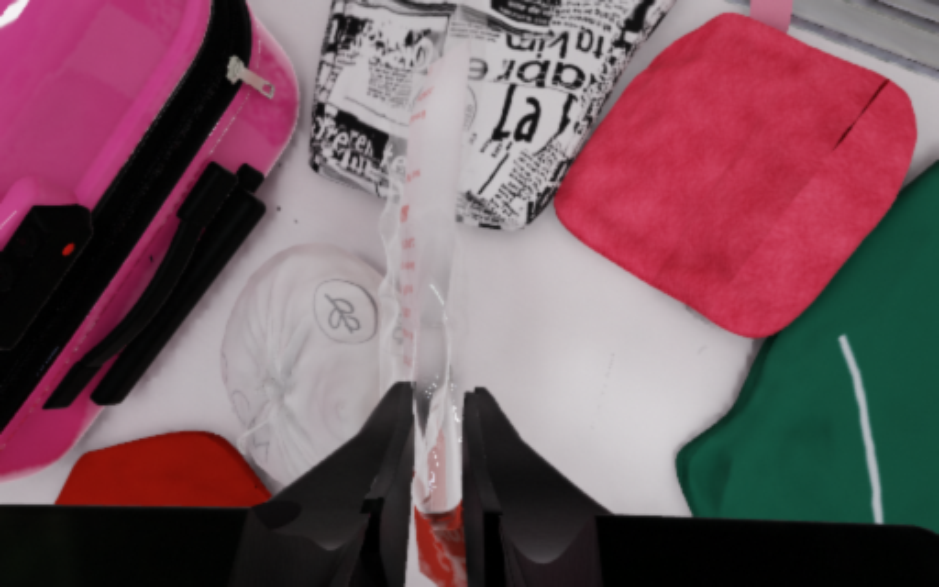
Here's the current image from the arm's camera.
What's the remaining forward stroke to the pink folded cloth at (749,110)?
Answer:
Approx. 10.4 inches.
How far do the fingertips need to slide left or right to match up with the pink folded cloth at (749,110)?
Answer:
Right: 7.2 inches.
